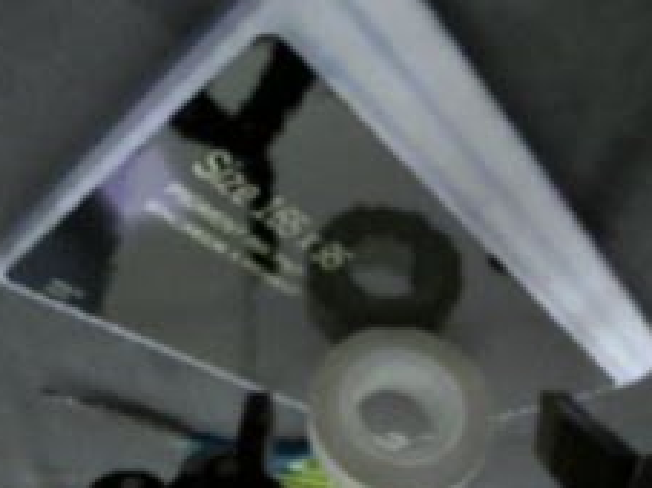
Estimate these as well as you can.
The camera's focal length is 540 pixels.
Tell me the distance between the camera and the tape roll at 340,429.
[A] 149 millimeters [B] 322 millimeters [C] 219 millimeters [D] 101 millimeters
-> A
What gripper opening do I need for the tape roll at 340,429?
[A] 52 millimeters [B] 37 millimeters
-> A
